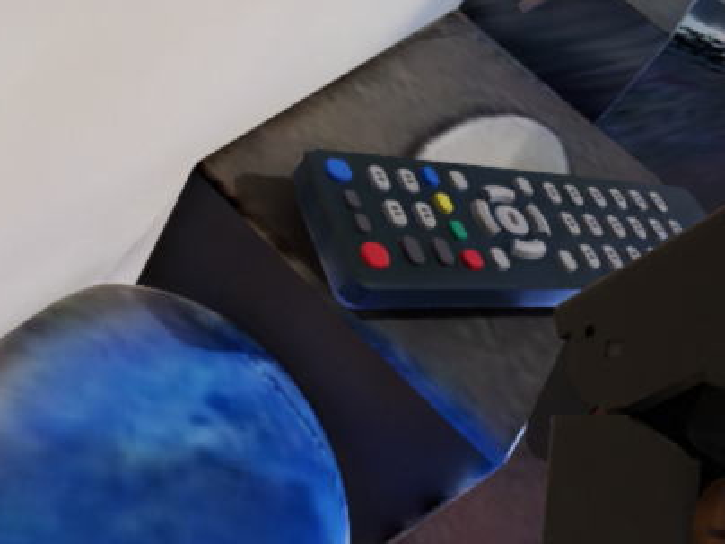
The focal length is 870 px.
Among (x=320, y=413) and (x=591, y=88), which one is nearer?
(x=320, y=413)

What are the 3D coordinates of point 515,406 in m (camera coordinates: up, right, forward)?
(-0.035, 0.040, 0.228)

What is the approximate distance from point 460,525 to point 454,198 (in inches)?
4.72

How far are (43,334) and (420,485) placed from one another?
0.340ft

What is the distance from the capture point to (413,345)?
224mm

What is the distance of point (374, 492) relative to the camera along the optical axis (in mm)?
242

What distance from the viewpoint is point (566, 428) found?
0.090 m

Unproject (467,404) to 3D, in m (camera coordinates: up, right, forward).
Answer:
(-0.033, 0.026, 0.220)

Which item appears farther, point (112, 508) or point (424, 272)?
point (424, 272)

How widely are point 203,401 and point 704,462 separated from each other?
5.57 inches

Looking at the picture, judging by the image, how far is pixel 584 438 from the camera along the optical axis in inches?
3.47

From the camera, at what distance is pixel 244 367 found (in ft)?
0.729

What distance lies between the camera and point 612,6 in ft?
1.115

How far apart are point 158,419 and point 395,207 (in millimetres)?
80

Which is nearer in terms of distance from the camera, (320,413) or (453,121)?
(320,413)

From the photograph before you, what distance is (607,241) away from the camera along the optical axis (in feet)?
0.876

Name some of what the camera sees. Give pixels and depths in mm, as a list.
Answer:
- black television remote control (478, 219): 240 mm

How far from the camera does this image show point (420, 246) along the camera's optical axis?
222 mm
